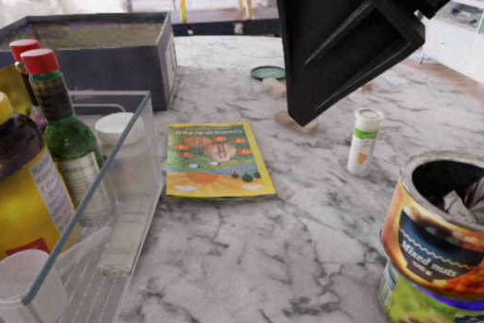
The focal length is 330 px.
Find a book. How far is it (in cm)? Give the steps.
Position in the image: (238, 161)
Opposite edges: (167, 162), (263, 161)
Span in pixels = √((263 − 167)² + (162 − 161)²) = 96 px
Real span ≈ 12.9 cm
Distance from the camera = focal length × real span ÷ span in pixels = 330 × 12.9 ÷ 96 = 44.3 cm
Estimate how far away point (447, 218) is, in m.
0.187
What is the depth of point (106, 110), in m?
0.586
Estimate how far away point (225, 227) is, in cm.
36.7
